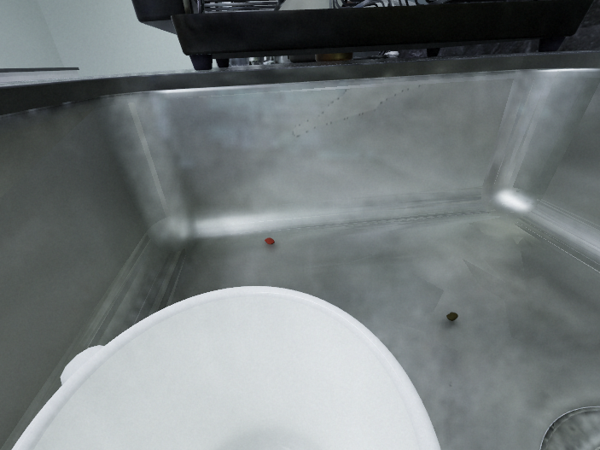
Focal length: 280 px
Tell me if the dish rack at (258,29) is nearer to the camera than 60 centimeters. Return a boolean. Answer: true
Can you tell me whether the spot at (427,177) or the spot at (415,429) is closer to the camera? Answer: spot at (415,429)
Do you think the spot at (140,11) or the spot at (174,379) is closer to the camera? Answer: spot at (174,379)
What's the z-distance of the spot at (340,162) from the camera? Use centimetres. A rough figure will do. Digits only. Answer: 27
